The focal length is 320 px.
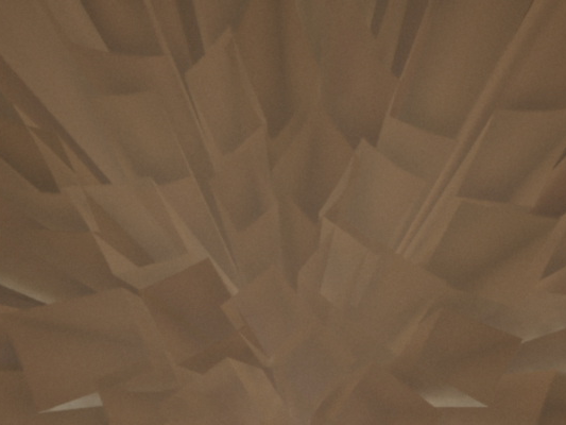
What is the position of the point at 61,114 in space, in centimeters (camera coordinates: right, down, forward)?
(-1.2, -0.5, 1.7)

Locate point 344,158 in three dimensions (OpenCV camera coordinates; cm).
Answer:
(0.3, -0.3, 1.8)

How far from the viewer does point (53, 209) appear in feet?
0.05

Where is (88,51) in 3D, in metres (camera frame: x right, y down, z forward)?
(-0.009, -0.007, 0.014)

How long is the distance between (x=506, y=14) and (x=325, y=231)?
0.51 inches

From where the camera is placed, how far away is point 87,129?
19mm

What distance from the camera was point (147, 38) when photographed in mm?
18

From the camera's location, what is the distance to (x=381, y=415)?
22 mm

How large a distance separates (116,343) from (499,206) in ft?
0.08

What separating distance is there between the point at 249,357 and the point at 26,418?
13mm

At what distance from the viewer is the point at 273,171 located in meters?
0.02

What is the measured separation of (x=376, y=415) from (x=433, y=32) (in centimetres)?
2.5

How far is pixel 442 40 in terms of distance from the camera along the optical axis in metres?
0.02

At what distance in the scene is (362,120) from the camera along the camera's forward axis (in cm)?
1.9

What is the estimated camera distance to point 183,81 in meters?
0.02

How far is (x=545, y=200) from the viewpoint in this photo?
0.02 m
